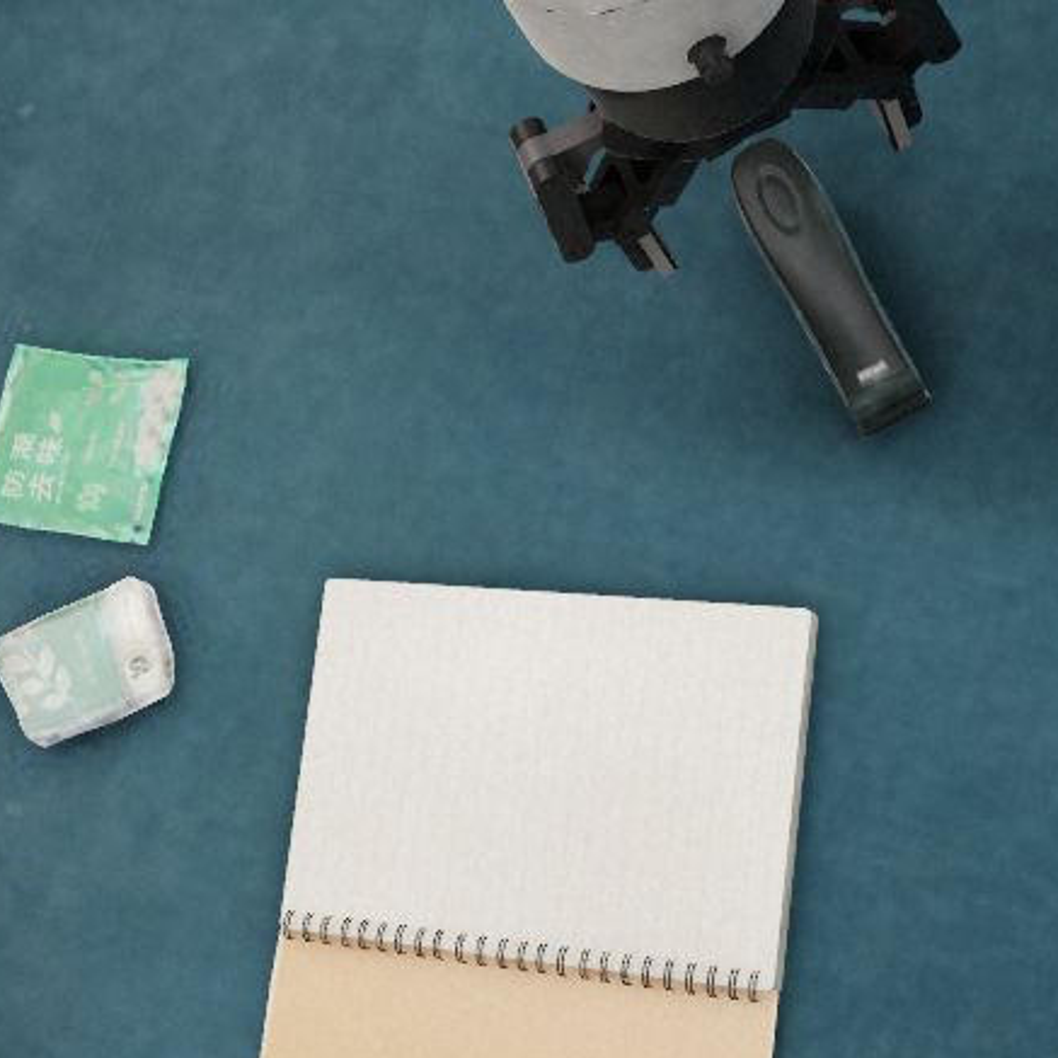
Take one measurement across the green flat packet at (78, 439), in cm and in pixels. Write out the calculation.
Real size ≈ 8.7 cm
Opposite edges: (64, 532), (92, 356)
Size in pixels = √((92 - 64)² + (532 - 356)²) = 178 px
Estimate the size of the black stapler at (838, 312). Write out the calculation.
Real size ≈ 12.5 cm
Opposite edges: (751, 142), (895, 423)
Size in pixels = √((895 - 751)² + (423 - 142)²) = 316 px
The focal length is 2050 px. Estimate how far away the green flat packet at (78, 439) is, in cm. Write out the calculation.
Distance from the camera = focal length · real size / size in pixels = 2050 · 8.7 / 178 = 100.2 cm
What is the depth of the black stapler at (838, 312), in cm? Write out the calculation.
Distance from the camera = focal length · real size / size in pixels = 2050 · 12.5 / 316 = 81.1 cm
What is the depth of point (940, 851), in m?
0.768
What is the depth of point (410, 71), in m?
0.951
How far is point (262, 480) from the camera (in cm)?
92.8
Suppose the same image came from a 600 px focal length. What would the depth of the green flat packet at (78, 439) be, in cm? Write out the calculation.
Distance from the camera = focal length · real size / size in pixels = 600 · 8.7 / 178 = 29.3 cm
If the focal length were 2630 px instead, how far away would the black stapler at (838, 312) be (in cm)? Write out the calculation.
Distance from the camera = focal length · real size / size in pixels = 2630 · 12.5 / 316 = 104.0 cm
